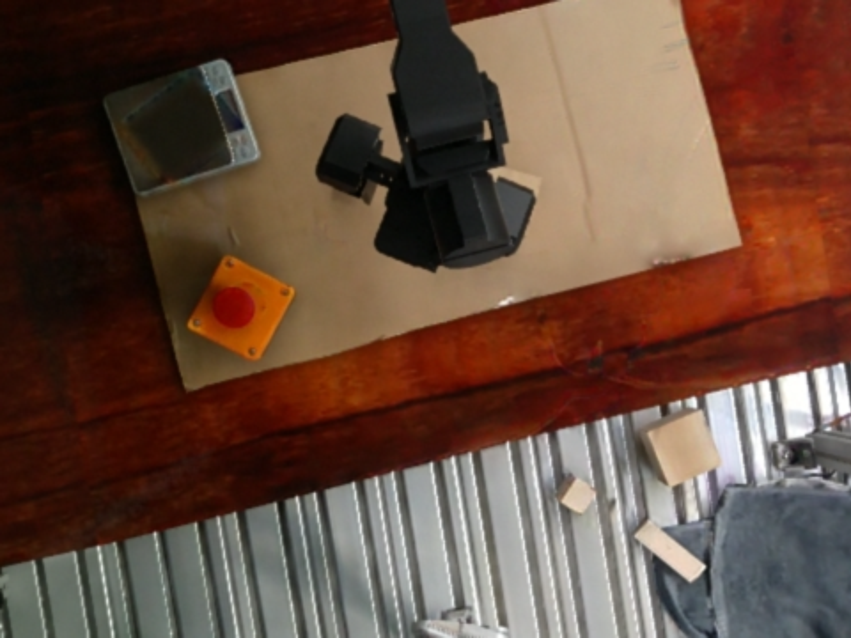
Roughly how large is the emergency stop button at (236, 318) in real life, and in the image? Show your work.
Actual size ≈ 7.9 cm
Opposite edges: (223, 345), (262, 271)
Apparent size = √((262 - 223)² + (345 - 271)²) = 84 px
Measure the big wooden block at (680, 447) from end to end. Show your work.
Actual size ≈ 7.0 cm
Opposite edges: (667, 415), (693, 477)
Apparent size = √((693 - 667)² + (477 - 415)²) = 67 px
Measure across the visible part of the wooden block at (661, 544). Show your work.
Actual size ≈ 8.0 cm
Opposite edges: (638, 525), (698, 574)
Apparent size = √((698 - 638)² + (574 - 525)²) = 77 px
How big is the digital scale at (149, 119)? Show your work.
Actual size ≈ 12.6 cm
Opposite edges: (119, 148), (244, 106)
Apparent size = √((244 - 119)² + (148 - 106)²) = 132 px
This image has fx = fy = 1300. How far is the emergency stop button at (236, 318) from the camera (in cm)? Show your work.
Distance from the camera = focal length · actual size / apparent size = 1300 · 7.9 / 84 = 122.3 cm
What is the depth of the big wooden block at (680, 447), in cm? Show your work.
Distance from the camera = focal length · actual size / apparent size = 1300 · 7.0 / 67 = 135.8 cm
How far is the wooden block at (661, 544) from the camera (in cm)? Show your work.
Distance from the camera = focal length · actual size / apparent size = 1300 · 8.0 / 77 = 135.1 cm
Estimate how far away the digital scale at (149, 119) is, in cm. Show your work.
Distance from the camera = focal length · actual size / apparent size = 1300 · 12.6 / 132 = 124.1 cm
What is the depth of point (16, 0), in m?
1.276
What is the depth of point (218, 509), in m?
1.294
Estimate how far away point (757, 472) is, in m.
1.357
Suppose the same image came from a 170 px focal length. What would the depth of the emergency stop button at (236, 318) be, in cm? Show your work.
Distance from the camera = focal length · actual size / apparent size = 170 · 7.9 / 84 = 16.0 cm
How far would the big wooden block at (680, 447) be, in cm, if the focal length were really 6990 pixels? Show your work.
Distance from the camera = focal length · actual size / apparent size = 6990 · 7.0 / 67 = 730.3 cm
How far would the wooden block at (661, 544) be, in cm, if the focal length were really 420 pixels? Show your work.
Distance from the camera = focal length · actual size / apparent size = 420 · 8.0 / 77 = 43.6 cm
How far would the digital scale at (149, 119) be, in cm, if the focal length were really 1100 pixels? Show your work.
Distance from the camera = focal length · actual size / apparent size = 1100 · 12.6 / 132 = 105.0 cm
